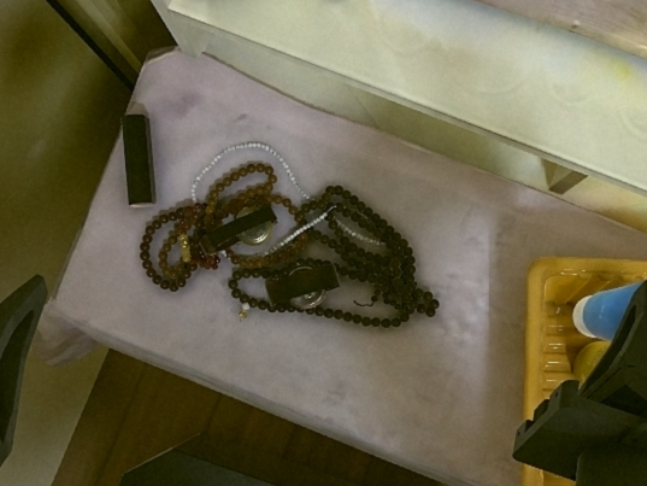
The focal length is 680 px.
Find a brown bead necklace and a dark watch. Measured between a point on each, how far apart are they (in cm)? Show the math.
Brown bead necklace: pixel (235, 204), depth ≈ 56.4 cm
Dark watch: pixel (315, 286), depth ≈ 52.1 cm
Gap in the image plane ≈ 9.6 cm
Depth gap = 56.4 - 52.1 = 4.3 cm
Total distance = √(gap in the image plane² + depth gap²) = √(9.6² + 4.3²) = 10.5 cm
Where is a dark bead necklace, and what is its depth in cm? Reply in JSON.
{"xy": [406, 297], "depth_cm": 54.9}
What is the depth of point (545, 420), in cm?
28.7
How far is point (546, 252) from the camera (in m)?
0.566
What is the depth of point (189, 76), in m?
0.579
